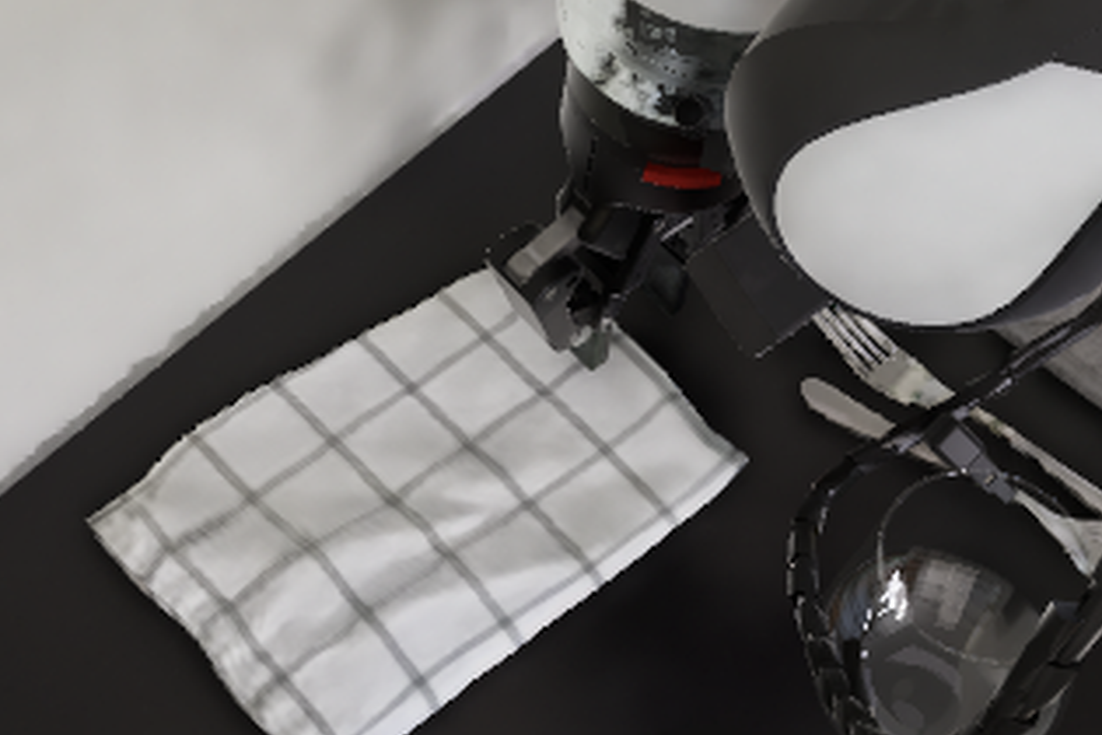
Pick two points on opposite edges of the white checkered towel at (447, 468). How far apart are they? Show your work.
Actual span ≈ 21.1 cm
Opposite edges: (205, 654), (625, 332)
Apparent span = √((625 − 205)² + (654 − 332)²) = 529 px
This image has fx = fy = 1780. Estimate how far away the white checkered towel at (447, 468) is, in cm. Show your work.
Depth = focal length × actual span ÷ apparent span = 1780 × 21.1 ÷ 529 = 71.0 cm
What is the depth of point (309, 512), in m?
0.671
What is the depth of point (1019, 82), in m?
0.369
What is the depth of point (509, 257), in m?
0.612
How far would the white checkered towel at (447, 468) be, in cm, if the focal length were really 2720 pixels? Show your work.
Depth = focal length × actual span ÷ apparent span = 2720 × 21.1 ÷ 529 = 108.5 cm
